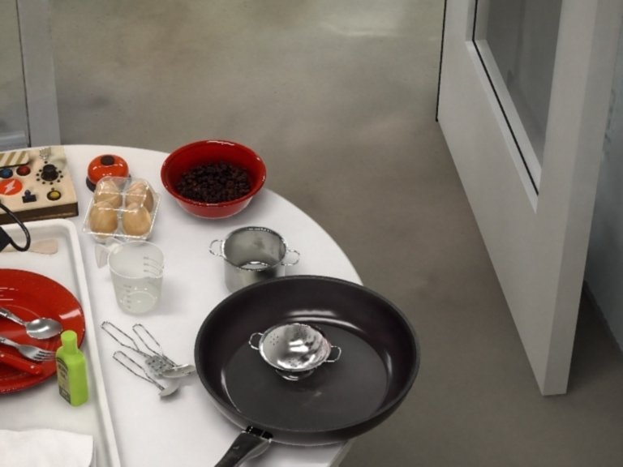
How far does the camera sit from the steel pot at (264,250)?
2.92 m
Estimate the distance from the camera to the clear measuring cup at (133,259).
2.87 m
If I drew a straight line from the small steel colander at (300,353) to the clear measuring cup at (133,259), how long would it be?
0.29 m
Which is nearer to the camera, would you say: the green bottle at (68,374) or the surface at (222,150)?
the green bottle at (68,374)
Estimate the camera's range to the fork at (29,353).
2.77 m
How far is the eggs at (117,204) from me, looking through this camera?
2.93 m
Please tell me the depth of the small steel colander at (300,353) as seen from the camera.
2.78 m
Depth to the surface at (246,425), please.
2.63 m
